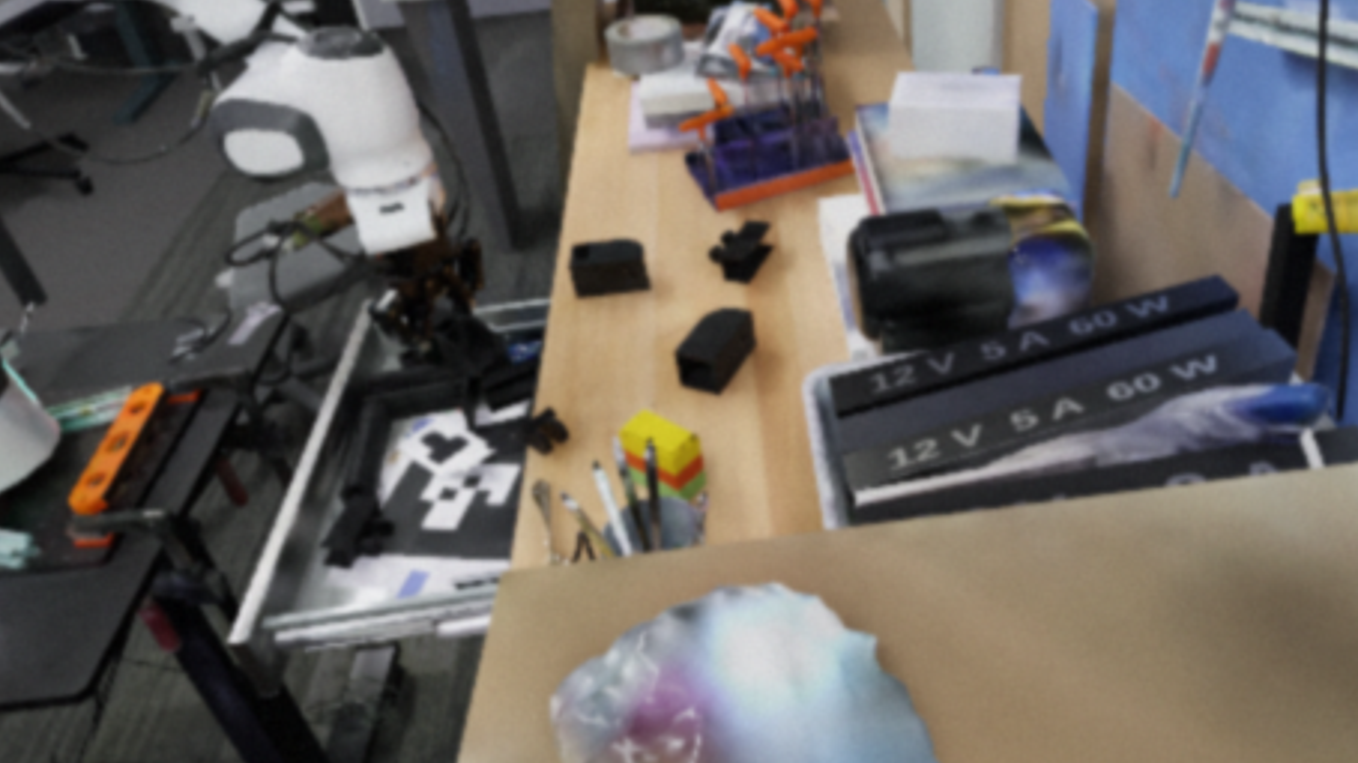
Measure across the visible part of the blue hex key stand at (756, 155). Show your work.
Real size ≈ 20.2 cm
Edges: (691, 174), (840, 132)
Size in pixels = √((840 − 691)² + (174 − 132)²) = 155 px
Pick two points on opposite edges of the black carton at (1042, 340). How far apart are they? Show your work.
Real size ≈ 31.2 cm
Edges: (831, 398), (1235, 288)
Size in pixels = √((1235 − 831)² + (398 − 288)²) = 419 px
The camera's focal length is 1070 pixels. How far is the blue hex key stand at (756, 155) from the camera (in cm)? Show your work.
Depth = focal length × real size ÷ size in pixels = 1070 × 20.2 ÷ 155 = 139.4 cm
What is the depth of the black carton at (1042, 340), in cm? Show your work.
Depth = focal length × real size ÷ size in pixels = 1070 × 31.2 ÷ 419 = 79.7 cm
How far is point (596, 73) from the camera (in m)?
1.690
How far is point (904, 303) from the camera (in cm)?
81.9
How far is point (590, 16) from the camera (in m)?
1.679
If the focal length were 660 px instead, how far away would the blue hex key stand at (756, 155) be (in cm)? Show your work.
Depth = focal length × real size ÷ size in pixels = 660 × 20.2 ÷ 155 = 86.0 cm
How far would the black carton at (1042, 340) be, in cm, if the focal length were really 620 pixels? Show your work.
Depth = focal length × real size ÷ size in pixels = 620 × 31.2 ÷ 419 = 46.2 cm
